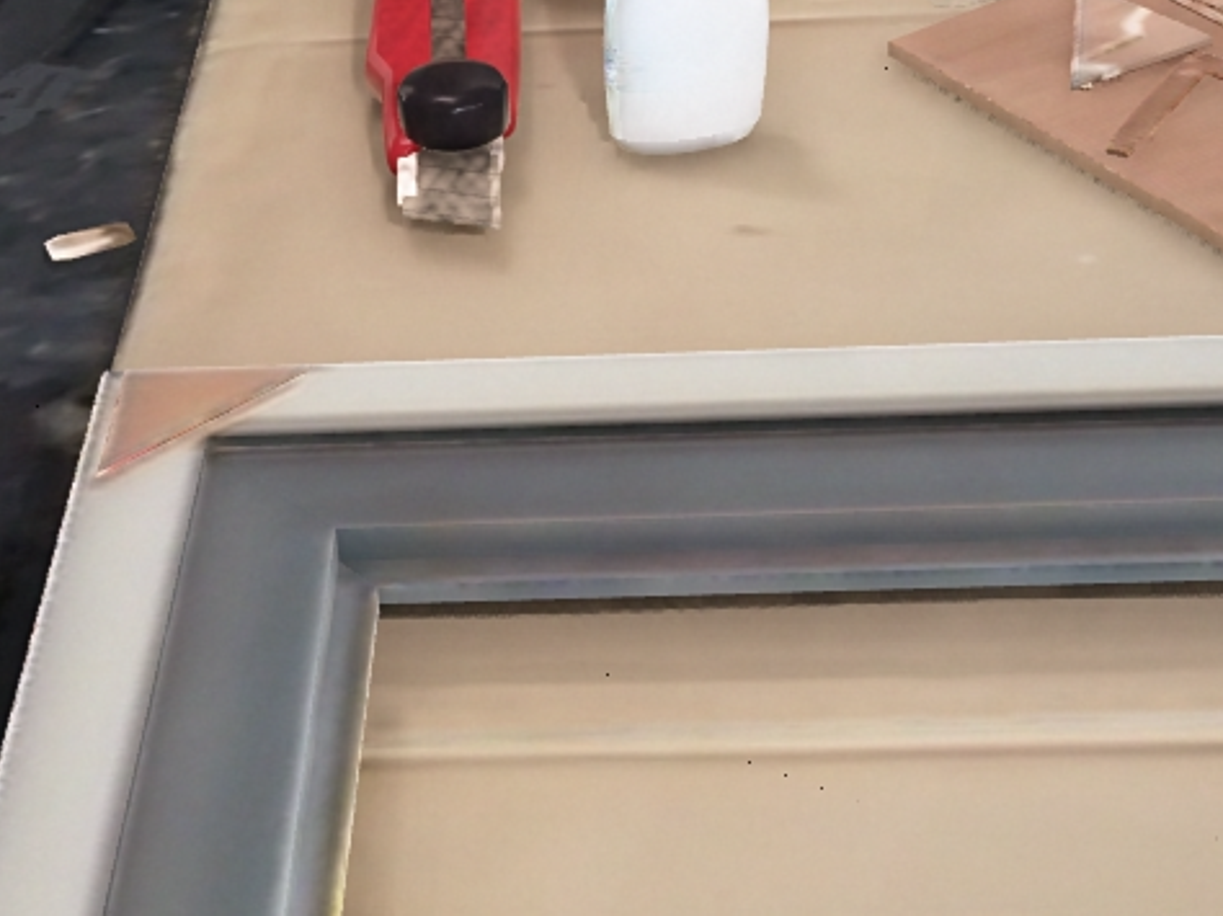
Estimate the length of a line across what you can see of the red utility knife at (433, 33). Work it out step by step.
Physical size ≈ 3.0 cm
Opposite edges: (369, 33), (520, 33)
Size in the image = 520 - 369 = 151 px
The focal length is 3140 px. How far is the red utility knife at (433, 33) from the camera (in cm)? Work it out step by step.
Depth = focal length · physical size / size in the image = 3140 · 3.0 / 151 = 62.4 cm
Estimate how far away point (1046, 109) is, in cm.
60.1
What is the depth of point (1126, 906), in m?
0.417
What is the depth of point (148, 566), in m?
0.460
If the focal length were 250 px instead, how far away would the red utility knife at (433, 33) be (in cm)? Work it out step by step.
Depth = focal length · physical size / size in the image = 250 · 3.0 / 151 = 5.0 cm
